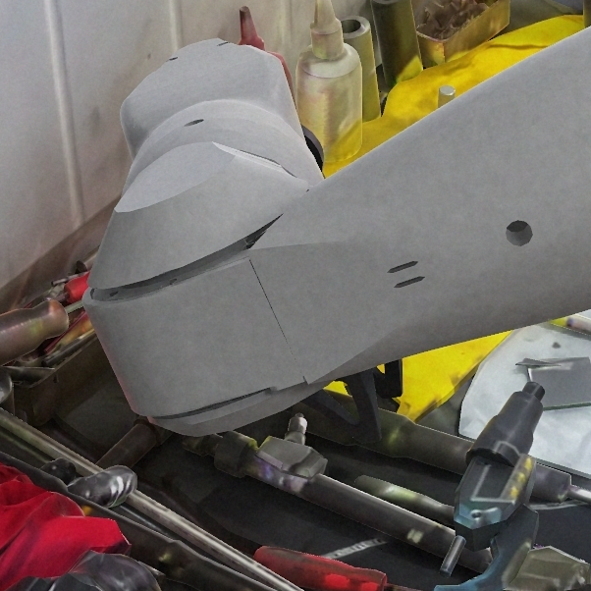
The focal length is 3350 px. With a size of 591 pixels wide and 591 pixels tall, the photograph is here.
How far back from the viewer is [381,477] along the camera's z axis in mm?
1992

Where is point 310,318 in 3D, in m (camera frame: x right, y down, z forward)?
(0.006, 0.010, 1.405)

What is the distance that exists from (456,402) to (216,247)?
63.8 centimetres

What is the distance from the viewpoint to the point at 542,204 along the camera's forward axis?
53.76 inches

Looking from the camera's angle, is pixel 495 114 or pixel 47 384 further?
pixel 47 384

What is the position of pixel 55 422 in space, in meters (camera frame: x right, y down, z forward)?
(-0.147, 0.078, 2.047)

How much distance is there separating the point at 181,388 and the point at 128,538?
44.4 cm

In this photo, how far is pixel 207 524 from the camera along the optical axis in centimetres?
197.8

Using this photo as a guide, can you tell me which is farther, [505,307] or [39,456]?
[39,456]

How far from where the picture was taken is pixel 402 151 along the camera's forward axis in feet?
4.58

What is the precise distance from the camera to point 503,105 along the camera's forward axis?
1.38 m

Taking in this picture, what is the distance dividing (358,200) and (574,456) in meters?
0.63

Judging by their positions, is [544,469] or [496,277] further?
[544,469]

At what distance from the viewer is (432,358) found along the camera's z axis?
2.06 m

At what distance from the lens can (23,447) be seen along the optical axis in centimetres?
195.3

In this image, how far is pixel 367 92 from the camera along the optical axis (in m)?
2.23

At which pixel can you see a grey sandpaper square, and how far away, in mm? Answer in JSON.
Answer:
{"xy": [579, 380], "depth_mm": 2038}

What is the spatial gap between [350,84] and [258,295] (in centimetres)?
77.7
